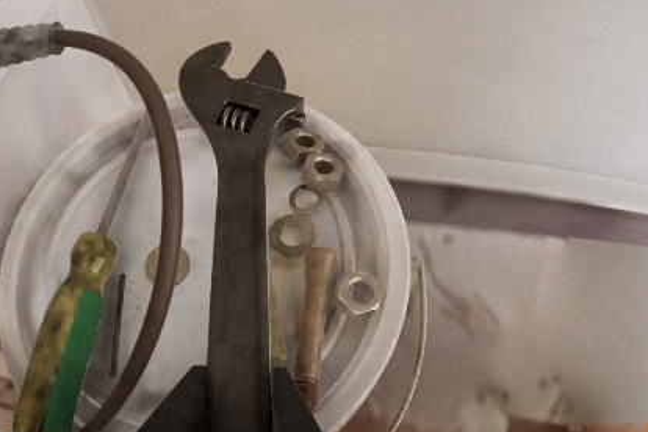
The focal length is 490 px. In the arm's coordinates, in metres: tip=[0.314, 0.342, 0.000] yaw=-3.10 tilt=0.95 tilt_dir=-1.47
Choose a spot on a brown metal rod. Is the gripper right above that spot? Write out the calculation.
Brown metal rod: at (318, 257)
Going straight down, the gripper lands at: (251, 393)
Error right in the image ≈ 0.026 m
Error up in the image ≈ 0.048 m
Image right, in the arm's axes = (cos(yaw), sin(yaw)) = (cos(-3.10), sin(-3.10)) = (-0.999, -0.042)
Image up, in the arm's axes = (-sin(yaw), cos(yaw)) = (0.042, -0.999)
Move = error right × image right + error up × image up = 0.026 × (-0.999, -0.042) + 0.048 × (0.042, -0.999) = (-0.024, -0.049) m
Target = tip + move = (0.314, 0.342) + (-0.024, -0.049) = (0.290, 0.293) m
Distance to move = √((-0.024)² + (-0.049)²) = 0.055 m
Lined up (within 0.02 m)? 0.055 ≥ 0.02, so no
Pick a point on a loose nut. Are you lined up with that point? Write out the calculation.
Loose nut: at (349, 277)
Going straight down, the gripper lands at: (251, 393)
Error right in the image ≈ 0.037 m
Error up in the image ≈ 0.042 m
Image right, in the arm's axes = (cos(yaw), sin(yaw)) = (cos(-3.10), sin(-3.10)) = (-0.999, -0.042)
Image up, in the arm's axes = (-sin(yaw), cos(yaw)) = (0.042, -0.999)
Move = error right × image right + error up × image up = 0.037 × (-0.999, -0.042) + 0.042 × (0.042, -0.999) = (-0.035, -0.044) m
Target = tip + move = (0.314, 0.342) + (-0.035, -0.044) = (0.279, 0.298) m
Distance to move = √((-0.035)² + (-0.044)²) = 0.056 m
Lined up (within 0.02 m)? 0.056 ≥ 0.02, so no
